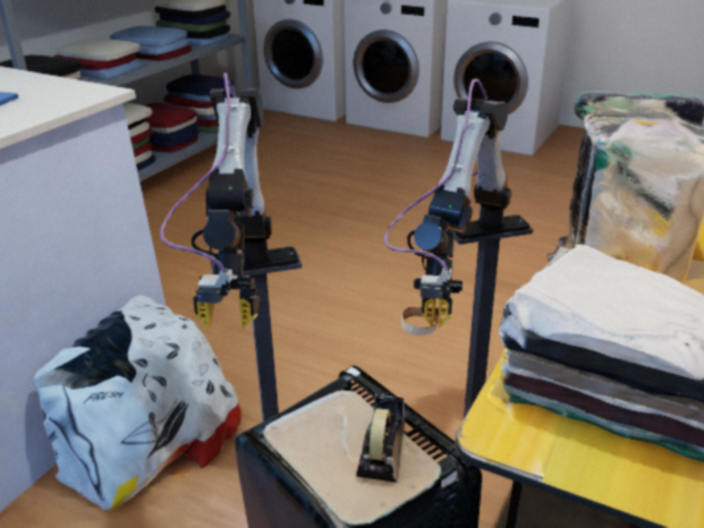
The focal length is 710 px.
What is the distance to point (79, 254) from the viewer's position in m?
2.041

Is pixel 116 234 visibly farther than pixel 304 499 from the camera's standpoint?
Yes

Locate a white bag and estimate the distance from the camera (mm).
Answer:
[147, 354], 2013 mm

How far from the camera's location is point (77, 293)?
2.066 metres

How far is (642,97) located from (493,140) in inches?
14.45

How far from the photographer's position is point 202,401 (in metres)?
2.096

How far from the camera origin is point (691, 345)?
109.0 cm

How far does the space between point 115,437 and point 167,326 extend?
34.8cm

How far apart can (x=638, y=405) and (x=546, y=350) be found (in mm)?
173

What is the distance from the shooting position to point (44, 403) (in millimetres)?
1910

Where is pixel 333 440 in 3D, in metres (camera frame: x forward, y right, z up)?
(1.398, -0.036, -0.347)

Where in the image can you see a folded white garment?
[563, 292]

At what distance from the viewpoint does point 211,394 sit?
7.002 ft

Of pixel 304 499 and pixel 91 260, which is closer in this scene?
pixel 304 499

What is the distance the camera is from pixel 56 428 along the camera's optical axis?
1.940 metres

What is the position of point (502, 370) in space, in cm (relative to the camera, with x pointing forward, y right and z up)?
(125.6, 26.9, -19.0)

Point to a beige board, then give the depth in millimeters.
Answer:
(325, 423), 1440 millimeters

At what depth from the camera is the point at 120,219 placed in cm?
215.5

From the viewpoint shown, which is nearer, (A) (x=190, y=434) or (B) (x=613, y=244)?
(B) (x=613, y=244)

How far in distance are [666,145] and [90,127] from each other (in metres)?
1.475
